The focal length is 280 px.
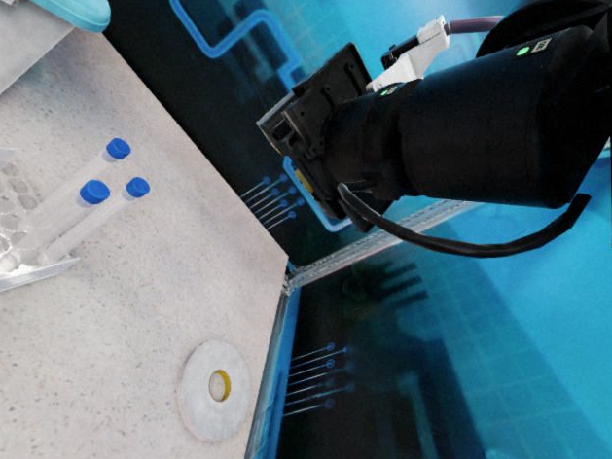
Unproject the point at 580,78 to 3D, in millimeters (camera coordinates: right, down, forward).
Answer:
(80, -44, 82)

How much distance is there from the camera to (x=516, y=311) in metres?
0.413

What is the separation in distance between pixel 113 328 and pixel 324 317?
1.377 feet

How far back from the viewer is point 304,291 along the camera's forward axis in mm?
770

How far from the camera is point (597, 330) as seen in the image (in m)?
0.342

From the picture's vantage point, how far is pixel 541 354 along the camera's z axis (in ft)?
1.167

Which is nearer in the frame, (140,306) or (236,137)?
(140,306)

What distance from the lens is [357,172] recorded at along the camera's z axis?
0.151 metres

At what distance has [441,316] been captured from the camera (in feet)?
1.562

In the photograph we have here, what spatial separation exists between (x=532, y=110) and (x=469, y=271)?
0.504m

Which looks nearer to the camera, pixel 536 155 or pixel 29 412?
pixel 536 155

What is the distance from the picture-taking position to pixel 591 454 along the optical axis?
272mm

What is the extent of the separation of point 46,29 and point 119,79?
0.300 meters

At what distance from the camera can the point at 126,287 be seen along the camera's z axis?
362mm

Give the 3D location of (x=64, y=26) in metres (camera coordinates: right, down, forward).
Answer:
(-0.232, -0.194, 0.271)

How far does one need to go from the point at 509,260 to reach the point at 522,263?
21 mm

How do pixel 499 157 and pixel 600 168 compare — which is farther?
pixel 600 168
